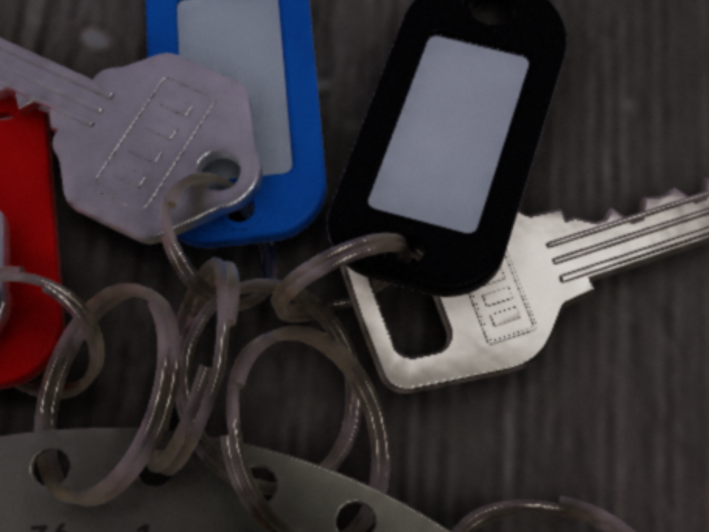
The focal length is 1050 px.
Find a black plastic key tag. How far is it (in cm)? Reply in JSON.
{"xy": [476, 94], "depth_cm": 13.6}
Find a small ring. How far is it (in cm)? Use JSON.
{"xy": [321, 260], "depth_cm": 11.6}
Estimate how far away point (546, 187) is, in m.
0.14
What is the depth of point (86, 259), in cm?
13.6
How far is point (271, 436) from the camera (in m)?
0.13
